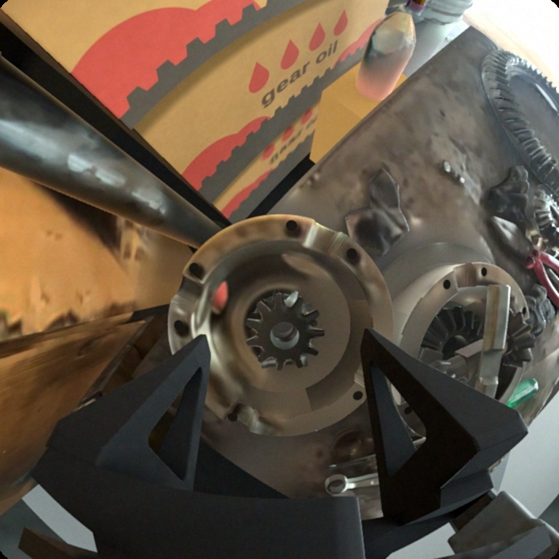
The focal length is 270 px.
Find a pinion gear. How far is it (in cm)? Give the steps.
Pixel: (278, 316)
Opposite edges: (257, 331), (324, 331)
Size in the image = 324 - 257 = 67 px
Real size: about 5.1 cm
Distance = focal length * real size / size in the image = 270 * 5.1 / 67 = 20.6 cm
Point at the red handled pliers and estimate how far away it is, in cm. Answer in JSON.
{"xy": [532, 260], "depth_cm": 23.5}
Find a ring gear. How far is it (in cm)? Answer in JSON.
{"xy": [544, 172], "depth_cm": 23.0}
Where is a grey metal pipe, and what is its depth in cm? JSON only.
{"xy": [76, 163], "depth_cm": 24.6}
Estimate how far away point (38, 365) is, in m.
0.19
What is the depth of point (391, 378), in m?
0.08
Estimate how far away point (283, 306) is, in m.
0.20
